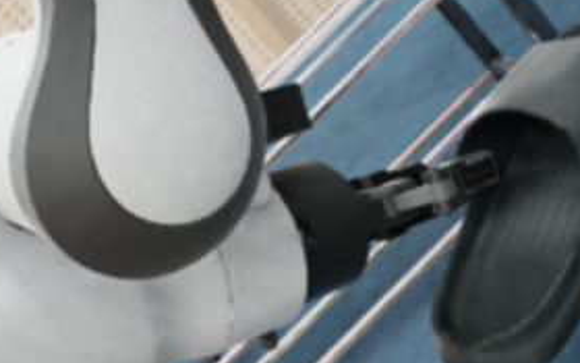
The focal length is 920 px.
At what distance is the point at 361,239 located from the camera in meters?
0.497

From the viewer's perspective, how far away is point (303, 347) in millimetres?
860

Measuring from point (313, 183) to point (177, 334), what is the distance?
4.41 inches

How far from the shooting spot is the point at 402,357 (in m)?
0.743

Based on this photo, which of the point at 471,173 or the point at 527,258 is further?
the point at 471,173

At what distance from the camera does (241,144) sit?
345mm

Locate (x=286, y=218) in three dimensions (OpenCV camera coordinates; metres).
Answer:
(-0.002, 0.019, 0.468)

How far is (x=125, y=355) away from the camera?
0.421 metres

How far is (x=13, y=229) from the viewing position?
0.413 meters

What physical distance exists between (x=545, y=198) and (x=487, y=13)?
58.2cm

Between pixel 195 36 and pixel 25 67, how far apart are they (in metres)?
0.064

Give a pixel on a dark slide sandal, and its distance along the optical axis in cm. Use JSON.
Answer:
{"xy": [506, 316], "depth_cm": 51.0}

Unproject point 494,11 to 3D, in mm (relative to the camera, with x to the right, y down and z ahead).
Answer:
(243, -202, 1087)

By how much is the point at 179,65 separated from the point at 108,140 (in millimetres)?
38

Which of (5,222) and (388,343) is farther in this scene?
(388,343)

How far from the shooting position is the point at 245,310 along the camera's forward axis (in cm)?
45.5

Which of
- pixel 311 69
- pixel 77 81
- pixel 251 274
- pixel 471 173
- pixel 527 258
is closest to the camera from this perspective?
pixel 77 81

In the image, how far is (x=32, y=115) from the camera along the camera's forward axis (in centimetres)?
32.0
